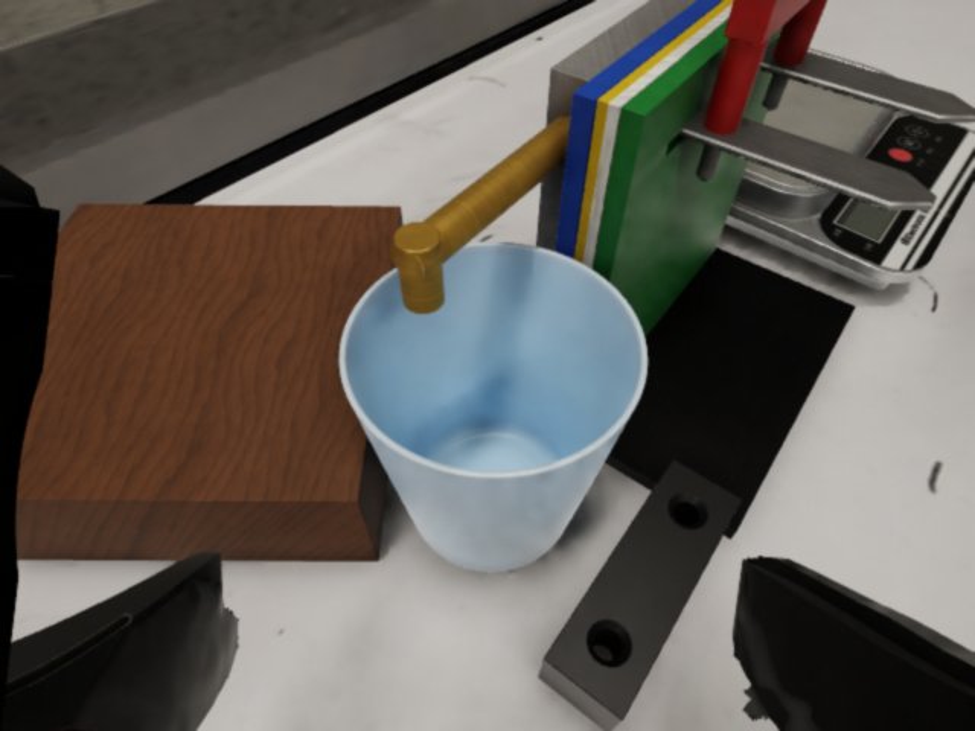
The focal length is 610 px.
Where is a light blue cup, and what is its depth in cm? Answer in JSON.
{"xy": [495, 389], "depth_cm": 21.5}
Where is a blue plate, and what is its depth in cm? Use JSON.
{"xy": [588, 92], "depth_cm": 14.0}
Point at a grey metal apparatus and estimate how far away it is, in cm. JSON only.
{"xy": [706, 384], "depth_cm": 23.9}
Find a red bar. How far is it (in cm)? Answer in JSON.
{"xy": [751, 46], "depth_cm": 14.1}
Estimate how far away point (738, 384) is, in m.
0.239
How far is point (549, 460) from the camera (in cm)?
22.0
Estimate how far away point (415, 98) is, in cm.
38.7
